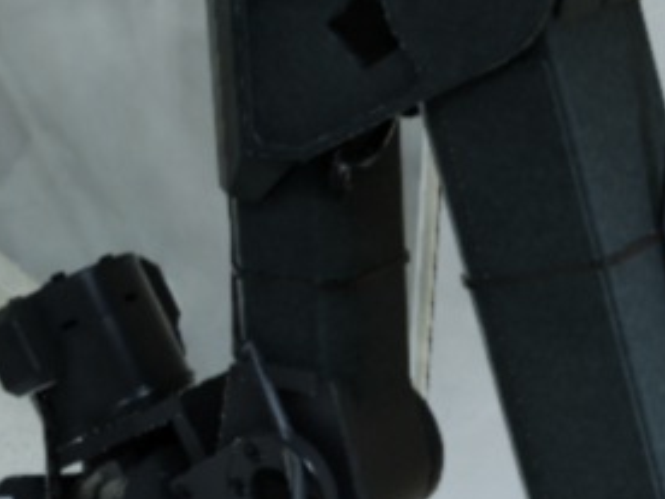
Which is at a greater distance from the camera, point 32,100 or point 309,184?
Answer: Comparing point 309,184 and point 32,100, the more distant object is point 32,100.
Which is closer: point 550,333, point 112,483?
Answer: From the camera's viewpoint, the closer of point 550,333 and point 112,483 is point 550,333.
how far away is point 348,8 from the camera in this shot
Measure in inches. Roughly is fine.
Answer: From where the picture was taken, point 348,8 is about 23 inches away.
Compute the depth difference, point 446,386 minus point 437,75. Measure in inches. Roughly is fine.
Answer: The offset in depth of point 446,386 relative to point 437,75 is 11 inches.
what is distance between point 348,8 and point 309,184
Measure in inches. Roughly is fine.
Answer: The actual distance between point 348,8 and point 309,184 is close to 2 inches.
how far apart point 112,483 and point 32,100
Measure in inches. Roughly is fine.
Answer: Point 112,483 and point 32,100 sit about 12 inches from each other.
